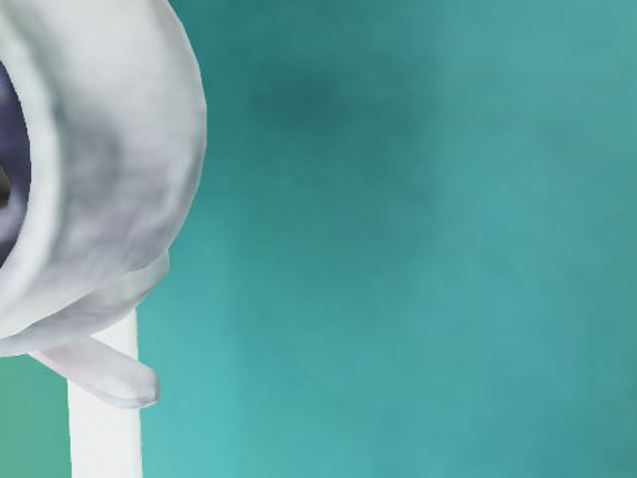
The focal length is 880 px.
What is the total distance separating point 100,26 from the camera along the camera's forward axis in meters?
0.12

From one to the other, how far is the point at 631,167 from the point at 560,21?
36mm

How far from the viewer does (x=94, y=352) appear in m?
0.16

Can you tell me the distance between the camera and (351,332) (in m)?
0.24

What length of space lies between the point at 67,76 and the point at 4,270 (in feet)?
0.09

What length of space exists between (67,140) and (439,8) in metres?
0.13

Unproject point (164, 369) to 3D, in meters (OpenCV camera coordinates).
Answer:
(-0.051, 0.044, 0.294)

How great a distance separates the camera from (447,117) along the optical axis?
8.62 inches

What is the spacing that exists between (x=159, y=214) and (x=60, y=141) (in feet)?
0.09

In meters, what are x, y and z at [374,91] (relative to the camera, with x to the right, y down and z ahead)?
(0.015, -0.038, 0.231)

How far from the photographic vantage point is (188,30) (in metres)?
0.27

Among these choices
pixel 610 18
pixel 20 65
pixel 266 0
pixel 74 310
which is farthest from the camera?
pixel 266 0

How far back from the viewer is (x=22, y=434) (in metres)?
0.35

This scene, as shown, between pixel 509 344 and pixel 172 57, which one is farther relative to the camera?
pixel 509 344

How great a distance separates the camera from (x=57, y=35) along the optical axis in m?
0.11

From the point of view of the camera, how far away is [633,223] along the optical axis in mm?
195

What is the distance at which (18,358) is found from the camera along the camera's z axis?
1.148 ft

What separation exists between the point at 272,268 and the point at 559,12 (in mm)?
108

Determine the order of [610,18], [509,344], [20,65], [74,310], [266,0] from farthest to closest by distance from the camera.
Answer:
1. [266,0]
2. [509,344]
3. [610,18]
4. [74,310]
5. [20,65]

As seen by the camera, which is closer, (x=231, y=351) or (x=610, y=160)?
(x=610, y=160)

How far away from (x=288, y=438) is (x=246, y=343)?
0.03 metres

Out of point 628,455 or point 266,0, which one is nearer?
point 628,455

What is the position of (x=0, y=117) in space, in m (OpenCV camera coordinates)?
(-0.040, -0.015, 0.111)
